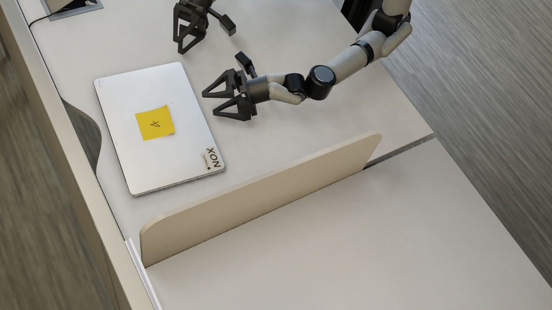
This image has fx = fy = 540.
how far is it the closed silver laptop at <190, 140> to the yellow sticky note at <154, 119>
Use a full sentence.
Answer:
The real-world distance between the closed silver laptop at <190, 140> and the yellow sticky note at <154, 119> is approximately 0.10 metres.
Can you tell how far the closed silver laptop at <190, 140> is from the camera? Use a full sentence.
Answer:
The closed silver laptop at <190, 140> is at a depth of 1.24 metres.
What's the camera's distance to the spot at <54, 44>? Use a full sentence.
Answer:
The range from the camera to the spot at <54, 44> is 1.33 metres.
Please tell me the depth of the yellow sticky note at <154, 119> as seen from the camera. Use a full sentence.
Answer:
The yellow sticky note at <154, 119> has a depth from the camera of 1.25 metres.
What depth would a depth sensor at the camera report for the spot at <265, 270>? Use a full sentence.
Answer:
The camera sees the spot at <265, 270> at a depth of 1.12 metres.
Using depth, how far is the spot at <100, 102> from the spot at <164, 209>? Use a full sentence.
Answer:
The Euclidean distance from the spot at <100, 102> to the spot at <164, 209> measures 0.31 metres.
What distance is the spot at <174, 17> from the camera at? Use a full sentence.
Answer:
The spot at <174, 17> has a depth from the camera of 1.26 metres.
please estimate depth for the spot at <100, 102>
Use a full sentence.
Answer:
Measured from the camera, the spot at <100, 102> is 1.25 metres away.
